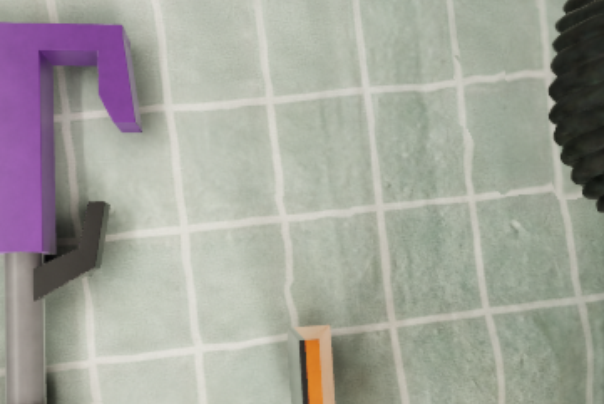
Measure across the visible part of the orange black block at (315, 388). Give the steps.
Real span ≈ 1.7 cm
Endpoints: (289, 390), (334, 387)
Span in pixels = √((334 − 289)² + (390 − 387)²) = 45 px
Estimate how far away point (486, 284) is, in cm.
22.4
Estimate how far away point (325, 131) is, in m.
0.217
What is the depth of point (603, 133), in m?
0.133
